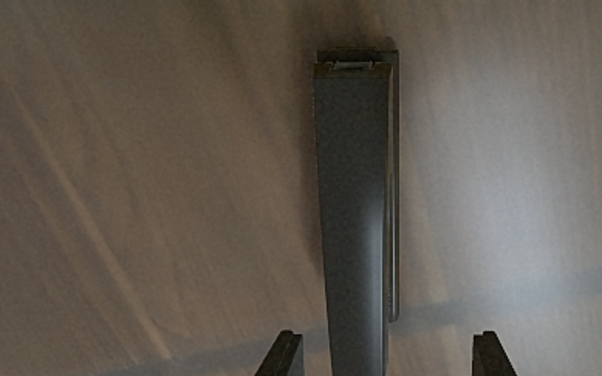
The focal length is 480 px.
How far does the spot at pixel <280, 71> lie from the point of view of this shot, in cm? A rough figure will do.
23 centimeters
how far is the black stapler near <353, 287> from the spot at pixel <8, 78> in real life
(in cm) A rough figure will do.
19 centimeters
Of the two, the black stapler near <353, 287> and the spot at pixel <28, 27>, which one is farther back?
The spot at pixel <28, 27>
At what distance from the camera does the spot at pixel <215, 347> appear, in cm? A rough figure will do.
31 centimeters
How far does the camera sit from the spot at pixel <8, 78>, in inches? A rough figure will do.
10 inches
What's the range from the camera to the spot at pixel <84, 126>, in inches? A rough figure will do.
10 inches
